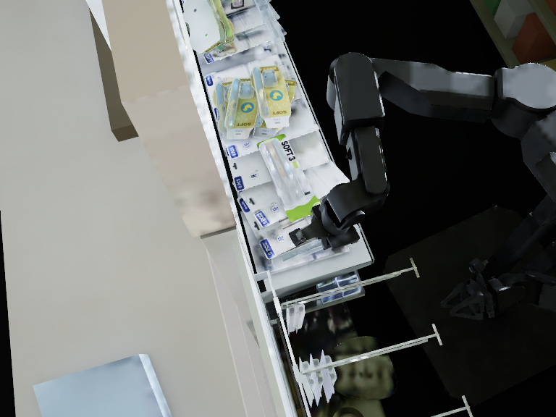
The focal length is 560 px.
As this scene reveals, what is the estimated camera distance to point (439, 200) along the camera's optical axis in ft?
8.28

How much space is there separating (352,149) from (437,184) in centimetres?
156.6

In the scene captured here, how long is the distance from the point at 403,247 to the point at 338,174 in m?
1.21

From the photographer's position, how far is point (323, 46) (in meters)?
2.93

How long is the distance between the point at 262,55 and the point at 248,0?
6.57 inches

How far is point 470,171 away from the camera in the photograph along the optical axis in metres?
2.57

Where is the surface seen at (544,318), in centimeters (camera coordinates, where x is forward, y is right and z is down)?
(203.2, 97.0, 39.9)

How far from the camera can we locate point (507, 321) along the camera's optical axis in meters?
2.04

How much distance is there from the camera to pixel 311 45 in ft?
9.62

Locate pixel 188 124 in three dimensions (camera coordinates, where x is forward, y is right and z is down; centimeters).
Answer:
(65.3, -10.4, -9.8)

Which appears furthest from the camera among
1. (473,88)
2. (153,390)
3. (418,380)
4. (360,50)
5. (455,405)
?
(360,50)

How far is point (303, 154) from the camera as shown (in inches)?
54.21

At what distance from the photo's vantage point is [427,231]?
246.8 cm

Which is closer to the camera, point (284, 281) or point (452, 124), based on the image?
point (284, 281)

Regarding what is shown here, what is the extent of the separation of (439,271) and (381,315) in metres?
0.34

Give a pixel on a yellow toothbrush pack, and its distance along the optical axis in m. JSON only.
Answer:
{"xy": [273, 87], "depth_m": 1.458}

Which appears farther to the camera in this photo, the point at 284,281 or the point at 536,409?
the point at 536,409

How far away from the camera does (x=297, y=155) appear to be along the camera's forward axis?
1.38m
